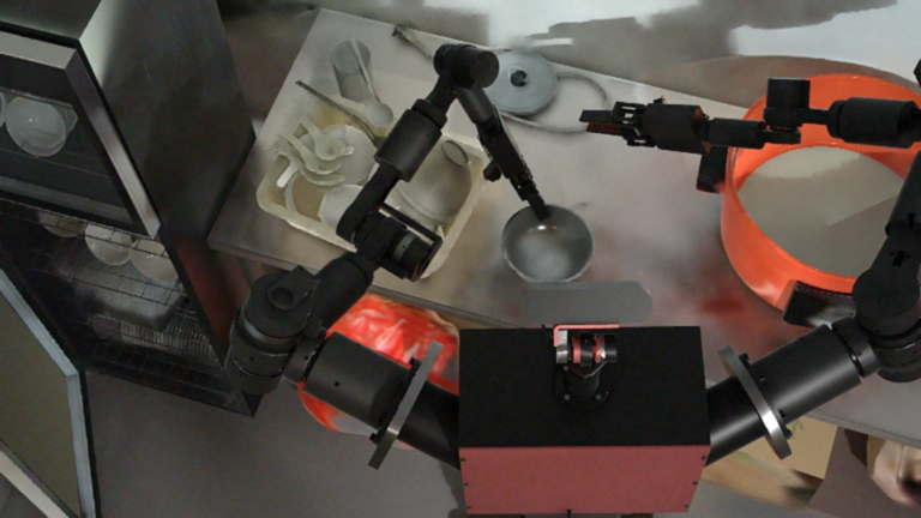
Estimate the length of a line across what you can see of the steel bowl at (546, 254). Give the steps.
Physical span: about 16.8 cm
Edges: (501, 244), (594, 240)
Span in pixels = sqrt((594 - 501)^2 + (244 - 240)^2) = 93 px
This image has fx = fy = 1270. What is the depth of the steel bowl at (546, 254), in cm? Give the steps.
Depth = focal length * physical span / span in pixels = 1270 * 16.8 / 93 = 229.4 cm
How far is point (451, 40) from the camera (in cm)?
262.3
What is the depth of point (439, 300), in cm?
233.3
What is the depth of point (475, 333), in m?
1.66
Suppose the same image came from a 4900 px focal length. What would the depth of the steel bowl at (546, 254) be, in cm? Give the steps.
Depth = focal length * physical span / span in pixels = 4900 * 16.8 / 93 = 885.2 cm
